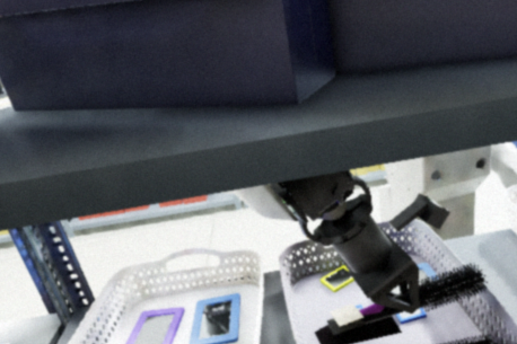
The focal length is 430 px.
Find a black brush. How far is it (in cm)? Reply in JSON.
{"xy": [340, 327], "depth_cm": 52.9}
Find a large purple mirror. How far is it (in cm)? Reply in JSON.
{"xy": [149, 329], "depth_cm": 68.4}
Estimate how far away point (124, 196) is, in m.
0.29
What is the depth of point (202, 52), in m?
0.35
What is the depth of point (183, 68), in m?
0.37
